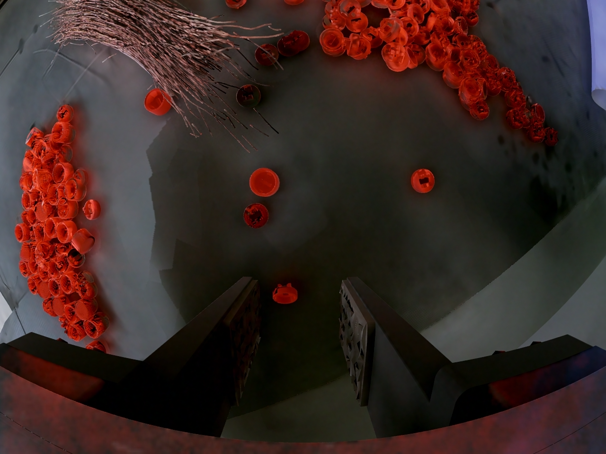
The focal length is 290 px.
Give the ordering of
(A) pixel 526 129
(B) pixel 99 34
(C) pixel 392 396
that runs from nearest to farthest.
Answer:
(C) pixel 392 396 < (B) pixel 99 34 < (A) pixel 526 129

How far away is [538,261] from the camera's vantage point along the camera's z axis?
0.509 ft

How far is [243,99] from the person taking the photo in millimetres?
142

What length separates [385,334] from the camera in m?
0.055

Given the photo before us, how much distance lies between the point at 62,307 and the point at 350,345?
20.4 centimetres

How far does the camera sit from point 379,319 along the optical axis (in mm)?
62

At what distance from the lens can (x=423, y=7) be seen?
134 millimetres

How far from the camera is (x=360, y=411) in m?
0.167

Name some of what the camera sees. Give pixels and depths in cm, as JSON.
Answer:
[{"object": "red shell", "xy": [83, 246], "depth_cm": 14.8}, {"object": "short red cylinder", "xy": [256, 208], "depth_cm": 15.1}, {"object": "red insert", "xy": [282, 290], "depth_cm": 14.7}]

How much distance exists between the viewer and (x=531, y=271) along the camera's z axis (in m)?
0.156

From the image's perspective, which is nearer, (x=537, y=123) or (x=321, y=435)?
(x=537, y=123)

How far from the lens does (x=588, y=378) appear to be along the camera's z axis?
1.6 centimetres

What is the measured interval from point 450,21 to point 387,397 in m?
0.197

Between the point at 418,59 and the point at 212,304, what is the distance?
16.3cm

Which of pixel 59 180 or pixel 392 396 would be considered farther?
pixel 59 180

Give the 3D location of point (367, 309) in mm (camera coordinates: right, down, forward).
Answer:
(17, 21, 72)

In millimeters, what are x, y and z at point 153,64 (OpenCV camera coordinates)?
(-78, -84, 121)

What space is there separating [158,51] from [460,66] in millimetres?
172
